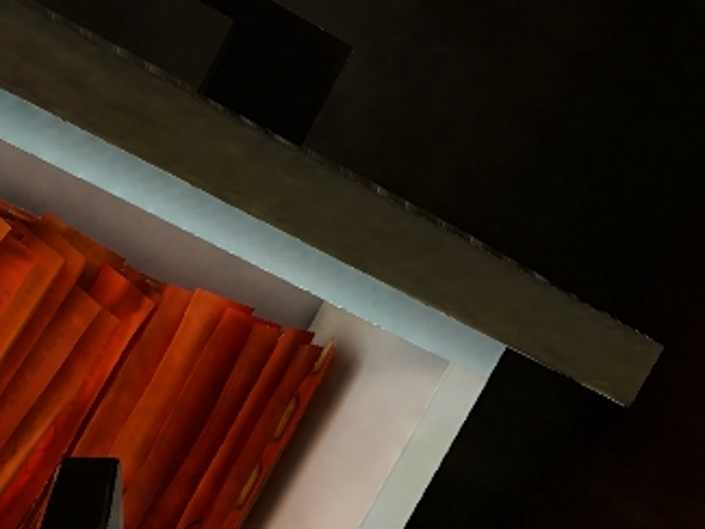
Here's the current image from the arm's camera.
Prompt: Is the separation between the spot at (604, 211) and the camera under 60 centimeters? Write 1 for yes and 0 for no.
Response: 0

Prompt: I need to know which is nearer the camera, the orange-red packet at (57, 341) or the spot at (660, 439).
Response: orange-red packet at (57, 341)

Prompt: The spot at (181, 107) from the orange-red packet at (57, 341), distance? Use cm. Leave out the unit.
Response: 11.6

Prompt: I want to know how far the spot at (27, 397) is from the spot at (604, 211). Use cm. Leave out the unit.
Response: 95.6

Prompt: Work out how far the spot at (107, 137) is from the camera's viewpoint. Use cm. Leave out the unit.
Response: 32.1

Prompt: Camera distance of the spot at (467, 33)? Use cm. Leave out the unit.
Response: 121.7

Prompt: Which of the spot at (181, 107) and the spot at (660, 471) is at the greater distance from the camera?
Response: spot at (660, 471)

